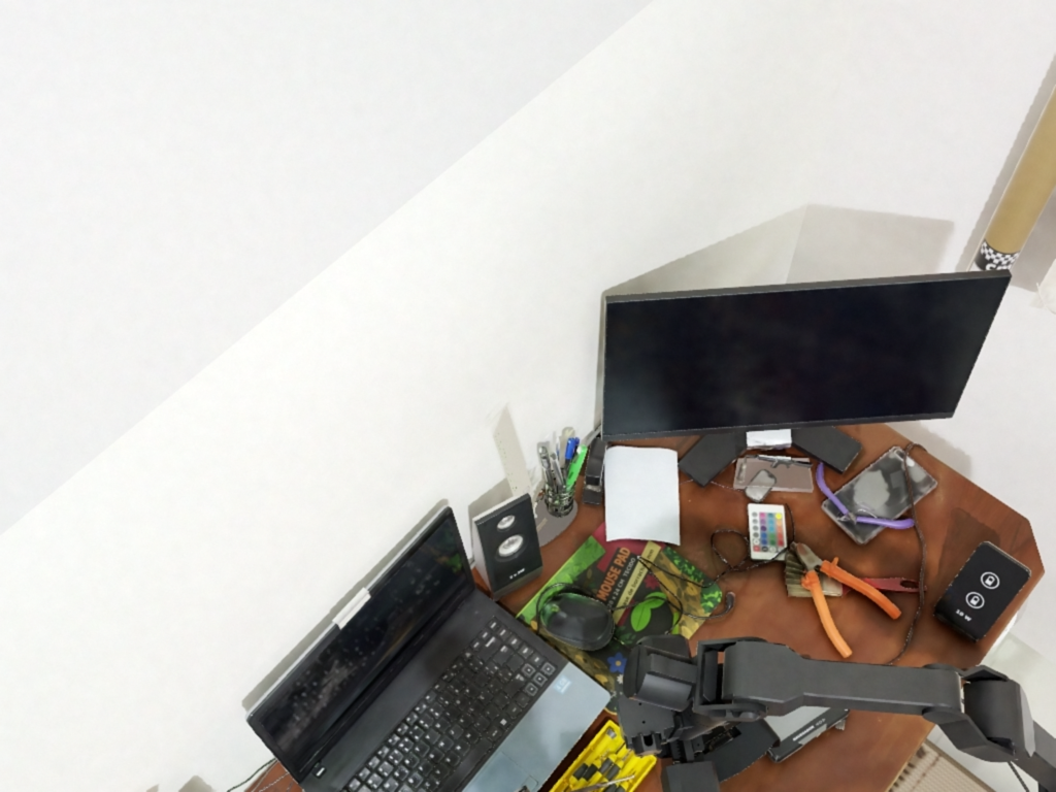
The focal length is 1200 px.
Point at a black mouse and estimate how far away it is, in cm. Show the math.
Position in the image: (581, 615)
Endpoints: (542, 608), (613, 632)
Size in the image = √((613 - 542)² + (632 - 608)²) = 75 px
Actual size ≈ 10.0 cm
Distance from the camera = focal length · actual size / size in the image = 1200 · 10.0 / 75 = 160.0 cm
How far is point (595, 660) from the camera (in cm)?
159.9
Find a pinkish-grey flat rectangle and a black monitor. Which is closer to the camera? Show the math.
Pinkish-grey flat rectangle: at (790, 468), depth ≈ 173.7 cm
Black monitor: at (809, 338), depth ≈ 153.3 cm
Depths: 153.3 < 173.7
Closer: black monitor
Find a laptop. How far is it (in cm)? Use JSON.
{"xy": [453, 702], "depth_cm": 154.7}
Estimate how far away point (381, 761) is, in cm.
150.8
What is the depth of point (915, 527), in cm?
169.7
